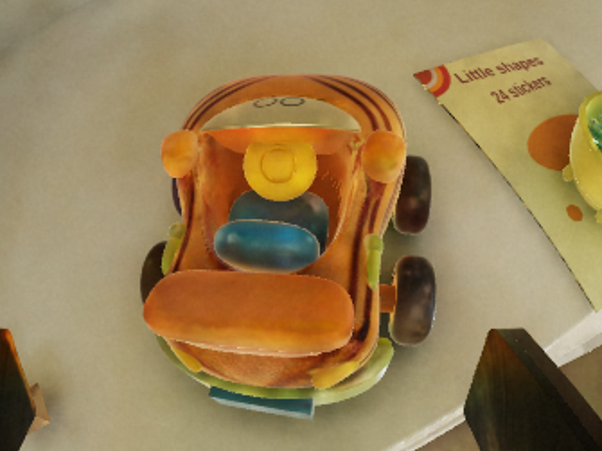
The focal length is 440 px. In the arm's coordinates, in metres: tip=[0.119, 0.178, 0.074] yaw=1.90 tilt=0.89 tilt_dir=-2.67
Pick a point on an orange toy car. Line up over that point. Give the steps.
Orange toy car: at (302, 308)
Spot straight below the gripper: (269, 366)
Error right in the image ≈ 0.010 m
Error up in the image ≈ 0.008 m
Image right, in the arm's axes = (cos(yaw), sin(yaw)) = (cos(1.90), sin(1.90)) = (-0.323, 0.946)
Image up, in the arm's axes = (-sin(yaw), cos(yaw)) = (-0.946, -0.323)
Move = error right * image right + error up * image up = 0.010 * (-0.323, 0.946) + 0.008 * (-0.946, -0.323) = (-0.011, 0.007) m
New position = tip + move = (0.119, 0.178) + (-0.011, 0.007) = (0.108, 0.185) m
Length of the move = sqrt((-0.011)^2 + 0.007^2) = 0.013 m
Lined up to begin with (within 0.02 m)? 0.013 < 0.02, so yes
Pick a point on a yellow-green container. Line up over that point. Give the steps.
Yellow-green container: at (597, 185)
Spot straight below the gripper: (269, 366)
Error right in the image ≈ 0.133 m
Error up in the image ≈ 0.065 m
Image right, in the arm's axes = (cos(yaw), sin(yaw)) = (cos(1.90), sin(1.90)) = (-0.323, 0.946)
Image up, in the arm's axes = (-sin(yaw), cos(yaw)) = (-0.946, -0.323)
Move = error right * image right + error up * image up = 0.133 * (-0.323, 0.946) + 0.065 * (-0.946, -0.323) = (-0.104, 0.105) m
New position = tip + move = (0.119, 0.178) + (-0.104, 0.105) = (0.015, 0.283) m
Length of the move = sqrt((-0.104)^2 + 0.105^2) = 0.148 m
Lined up to begin with (within 0.02 m)? 0.148 >= 0.02, so no
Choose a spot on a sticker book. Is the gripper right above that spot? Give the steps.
Sticker book: at (529, 135)
Spot straight below the gripper: (269, 366)
Error right in the image ≈ 0.121 m
Error up in the image ≈ 0.108 m
Image right, in the arm's axes = (cos(yaw), sin(yaw)) = (cos(1.90), sin(1.90)) = (-0.323, 0.946)
Image up, in the arm's axes = (-sin(yaw), cos(yaw)) = (-0.946, -0.323)
Move = error right * image right + error up * image up = 0.121 * (-0.323, 0.946) + 0.108 * (-0.946, -0.323) = (-0.141, 0.080) m
New position = tip + move = (0.119, 0.178) + (-0.141, 0.080) = (-0.022, 0.258) m
Length of the move = sqrt((-0.141)^2 + 0.080^2) = 0.162 m
Lined up (within 0.02 m)? 0.162 >= 0.02, so no
